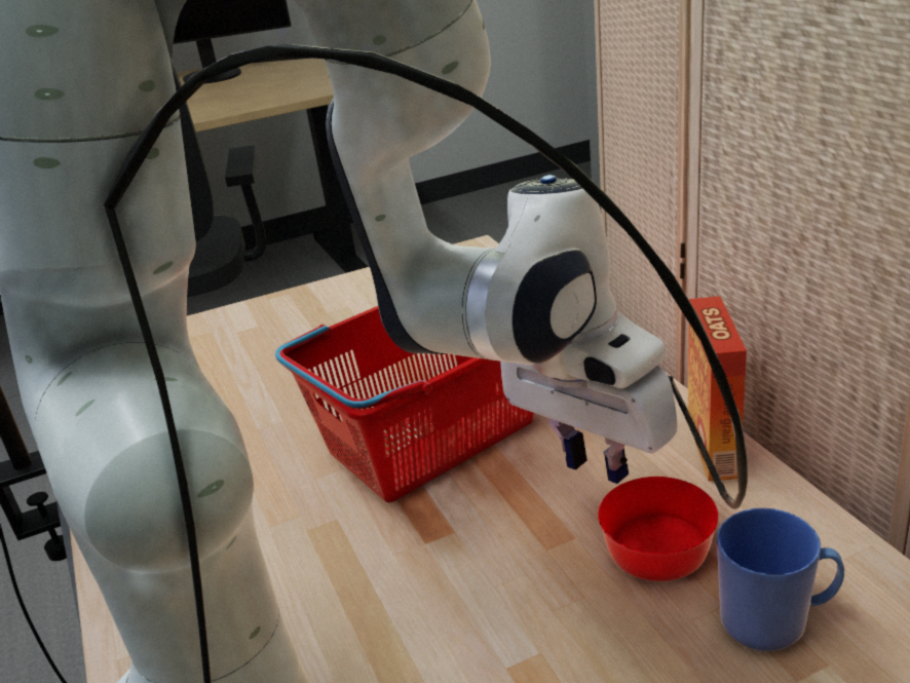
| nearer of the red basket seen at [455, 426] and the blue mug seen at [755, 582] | the blue mug |
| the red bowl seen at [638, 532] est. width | 115 millimetres |
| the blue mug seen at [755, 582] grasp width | 112 millimetres |
